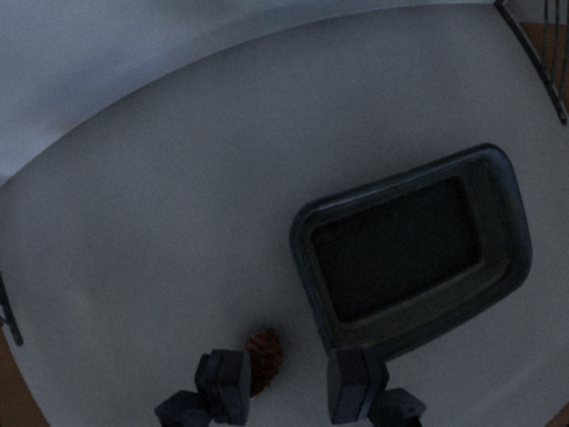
(1) Roughly how far is the grey container near (361, 290) from the spot at (459, 175) in the actual scene? I need it in cm.
Solution: Approx. 12.5 cm.
(2) What's the depth of the grey container near (361, 290) in this frame? I need it in cm.
Solution: Approx. 21.0 cm.
(3) Between the spot at (183, 177) and the spot at (351, 197), what's the distance? I need it in cm.
Solution: Approx. 13.7 cm.
(4) Using depth, how far is the spot at (293, 256) from the spot at (192, 321)? I need it in cm.
Solution: Approx. 11.9 cm.
(5) From the camera's point of view, is the spot at (183, 177) or the spot at (351, 197) farther away?
Solution: The spot at (183, 177).
(6) The spot at (201, 118) or the spot at (293, 256), which one's closer?
Solution: The spot at (293, 256).
(7) Using depth, how far is the spot at (201, 118) from the spot at (213, 105)? I need it in cm.
Solution: Approx. 1.5 cm.
(8) Estimate the distance between the camera and the spot at (213, 105). I need it in cm.
Solution: Approx. 22.0 cm.
